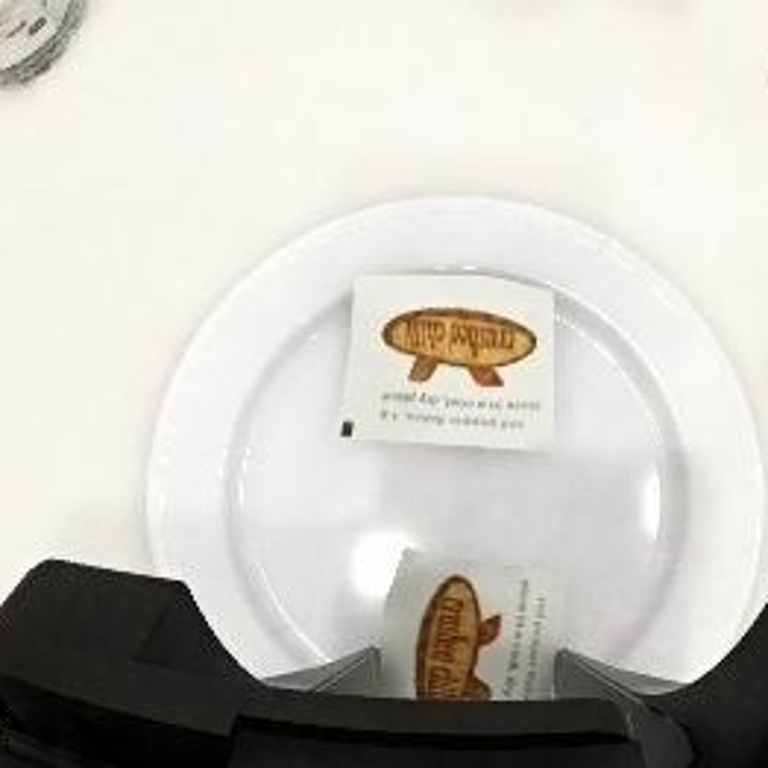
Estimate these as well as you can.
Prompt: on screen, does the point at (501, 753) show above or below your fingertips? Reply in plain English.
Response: In the picture, the point at (501, 753) is below the fingertips.

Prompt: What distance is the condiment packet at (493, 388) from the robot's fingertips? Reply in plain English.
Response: The gap from the gripper tips to the condiment packet at (493, 388) is around 7.9cm.

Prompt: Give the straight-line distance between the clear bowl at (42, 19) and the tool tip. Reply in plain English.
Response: From the fingertips, the distance to the clear bowl at (42, 19) comes to 32.8cm.

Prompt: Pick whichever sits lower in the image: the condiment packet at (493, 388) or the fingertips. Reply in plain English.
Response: The fingertips are lower in the image.

